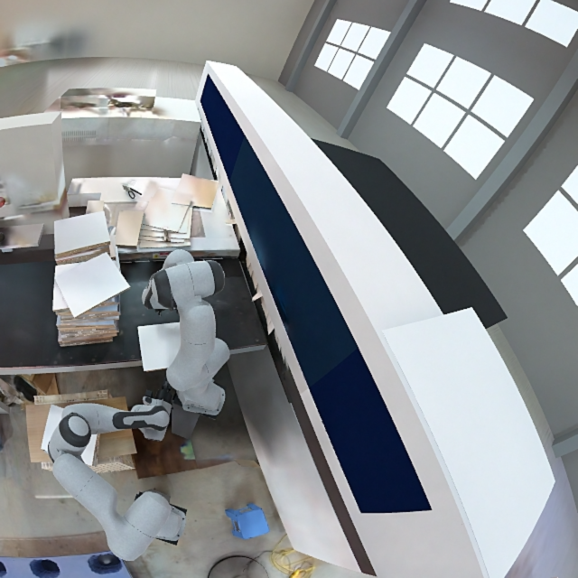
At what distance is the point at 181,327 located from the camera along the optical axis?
0.774 meters

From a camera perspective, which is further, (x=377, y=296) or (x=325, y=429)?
(x=325, y=429)

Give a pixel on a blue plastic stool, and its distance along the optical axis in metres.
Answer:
[249,522], 1.347 metres

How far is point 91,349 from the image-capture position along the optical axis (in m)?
1.105

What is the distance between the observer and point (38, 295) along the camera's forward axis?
3.637 ft

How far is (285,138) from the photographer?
62.07 inches

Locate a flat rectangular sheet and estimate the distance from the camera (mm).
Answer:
(161, 215), 1625 mm

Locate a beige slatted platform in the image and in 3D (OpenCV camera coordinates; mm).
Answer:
(55,398), at (-1231, 579, 1079)

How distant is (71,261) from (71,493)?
3.270ft

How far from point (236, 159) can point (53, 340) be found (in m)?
1.572

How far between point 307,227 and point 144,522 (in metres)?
1.159

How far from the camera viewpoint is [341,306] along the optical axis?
0.968 meters

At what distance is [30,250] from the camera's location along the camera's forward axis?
3.993 ft

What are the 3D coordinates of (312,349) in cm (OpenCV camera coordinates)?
(9.4, 24.8, 114.7)

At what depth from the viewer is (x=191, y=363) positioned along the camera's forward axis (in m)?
0.844

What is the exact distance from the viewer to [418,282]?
3.645ft

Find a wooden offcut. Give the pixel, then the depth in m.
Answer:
[131, 232], 1.444 m

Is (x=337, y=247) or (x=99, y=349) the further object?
(x=99, y=349)

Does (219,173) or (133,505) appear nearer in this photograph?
(133,505)

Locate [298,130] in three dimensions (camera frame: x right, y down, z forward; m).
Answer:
(0.066, -1.099, 1.780)

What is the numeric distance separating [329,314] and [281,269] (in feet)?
1.290
